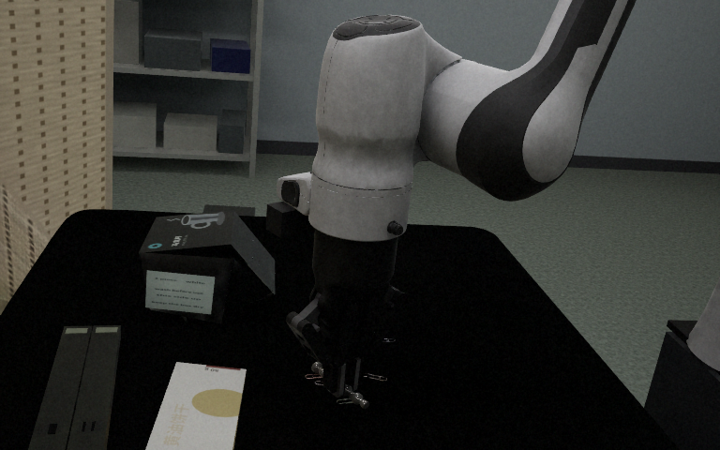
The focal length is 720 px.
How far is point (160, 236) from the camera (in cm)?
84.6
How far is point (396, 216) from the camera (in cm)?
60.2
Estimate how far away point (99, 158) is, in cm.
164.2
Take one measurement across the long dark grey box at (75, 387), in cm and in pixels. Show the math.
Physical span ≈ 6.5 cm
Edge pixels: (47, 384), (113, 392)
Span in pixels = √((113 − 47)² + (392 − 384)²) = 66 px
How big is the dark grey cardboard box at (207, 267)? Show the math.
Physical span ≈ 14.0 cm
Edge pixels: (202, 213), (212, 322)
Span in pixels = √((212 − 202)² + (322 − 213)²) = 109 px
